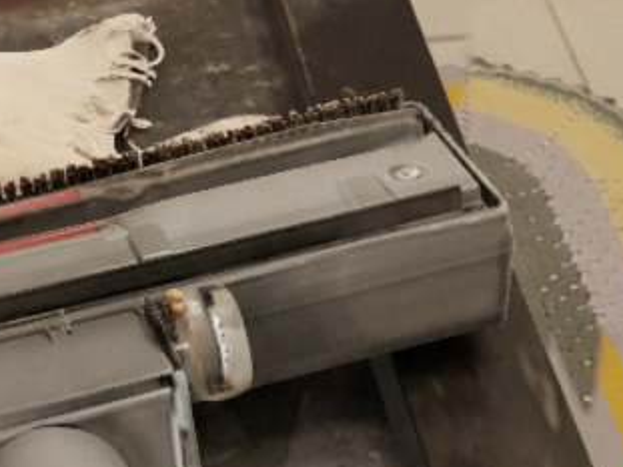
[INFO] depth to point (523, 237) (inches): 85.3
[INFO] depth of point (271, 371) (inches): 26.0
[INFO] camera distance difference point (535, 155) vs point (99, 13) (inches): 55.4
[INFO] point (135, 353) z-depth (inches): 24.3
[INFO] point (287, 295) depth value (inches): 25.5
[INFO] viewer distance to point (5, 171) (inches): 28.7
